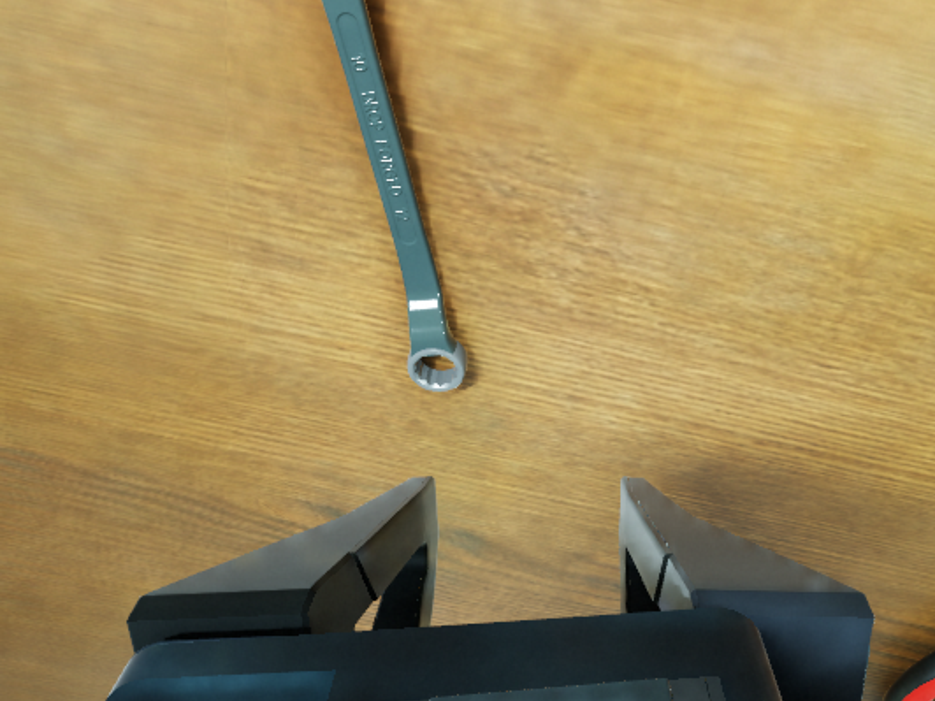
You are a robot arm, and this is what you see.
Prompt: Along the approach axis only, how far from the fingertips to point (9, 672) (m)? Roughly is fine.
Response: 0.15 metres.

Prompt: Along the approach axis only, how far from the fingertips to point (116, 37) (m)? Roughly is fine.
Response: 0.09 metres.

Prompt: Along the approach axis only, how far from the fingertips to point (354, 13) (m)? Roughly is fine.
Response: 0.07 metres.

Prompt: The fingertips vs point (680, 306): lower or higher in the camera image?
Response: Lower.

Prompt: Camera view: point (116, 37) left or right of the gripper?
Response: Left.

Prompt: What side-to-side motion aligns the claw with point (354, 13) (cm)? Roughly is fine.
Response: 4 centimetres to the left.

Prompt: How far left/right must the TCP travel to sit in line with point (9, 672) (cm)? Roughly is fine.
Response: 24 centimetres to the left.

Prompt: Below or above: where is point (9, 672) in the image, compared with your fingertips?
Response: Below.

